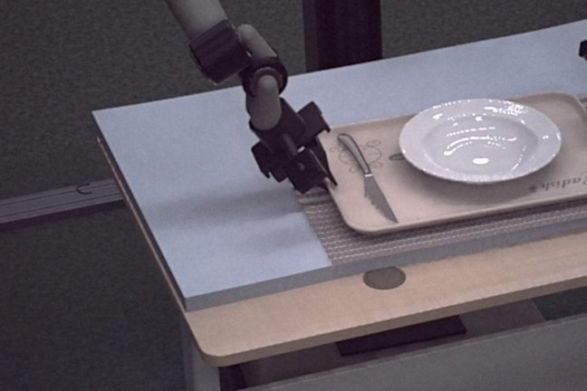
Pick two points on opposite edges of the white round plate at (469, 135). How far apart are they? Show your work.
Physical size ≈ 21.0 cm
Edge pixels: (398, 141), (561, 141)
Size in pixels = 561 - 398 = 163 px
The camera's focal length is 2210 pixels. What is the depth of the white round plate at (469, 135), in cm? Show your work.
Distance from the camera = focal length · physical size / size in pixels = 2210 · 21.0 / 163 = 284.7 cm
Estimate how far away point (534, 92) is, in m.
3.059
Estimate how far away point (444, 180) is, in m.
2.842
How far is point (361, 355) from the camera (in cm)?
333.3
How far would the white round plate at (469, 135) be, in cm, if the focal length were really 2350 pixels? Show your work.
Distance from the camera = focal length · physical size / size in pixels = 2350 · 21.0 / 163 = 302.8 cm
